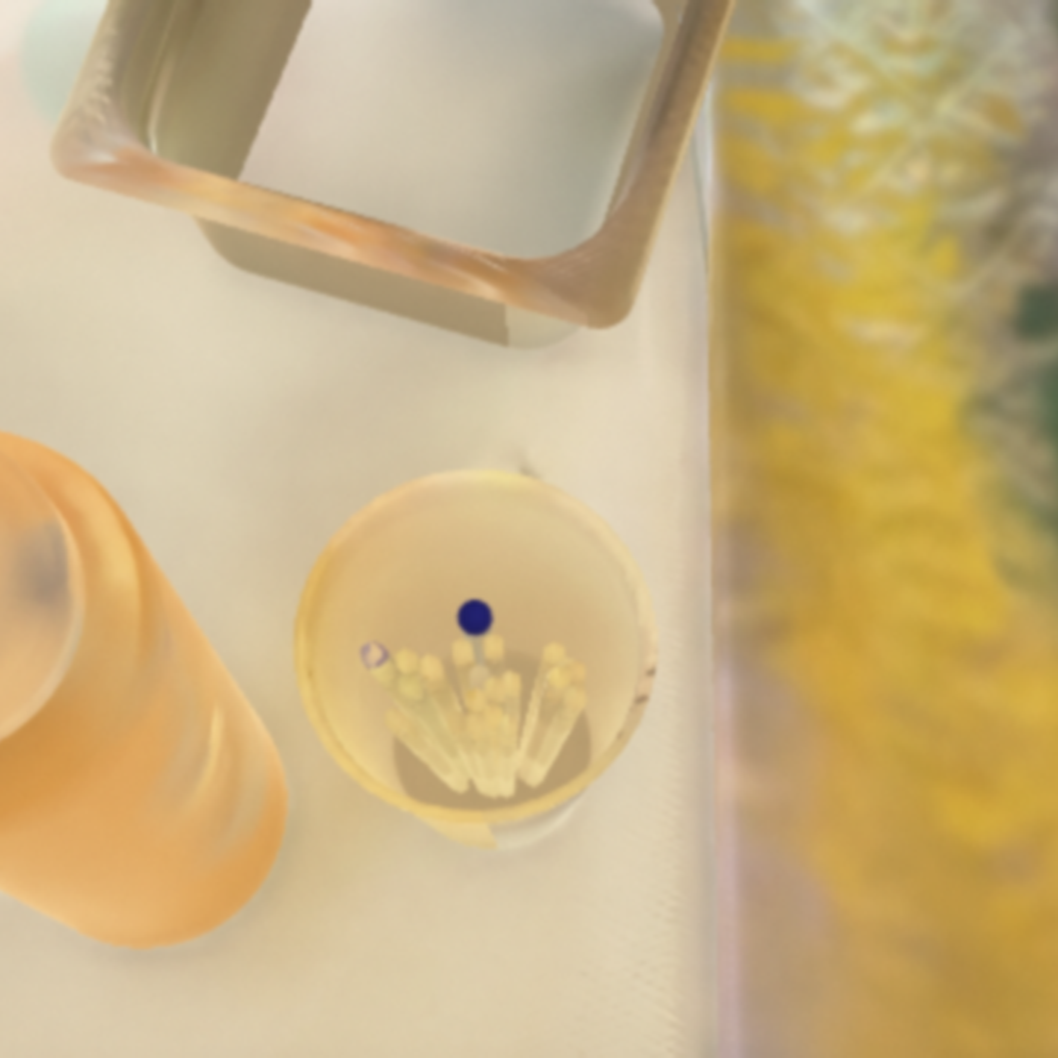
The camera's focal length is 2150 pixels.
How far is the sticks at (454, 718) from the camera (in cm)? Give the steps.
Real size: about 4.8 cm
Opposite edges: (385, 722), (578, 713)
Apparent size = sqrt((578 - 385)^2 + (722 - 713)^2) = 193 px
Depth = focal length * real size / apparent size = 2150 * 4.8 / 193 = 53.5 cm
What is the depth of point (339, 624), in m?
0.572
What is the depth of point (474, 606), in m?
0.527
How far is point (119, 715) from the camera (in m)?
0.443
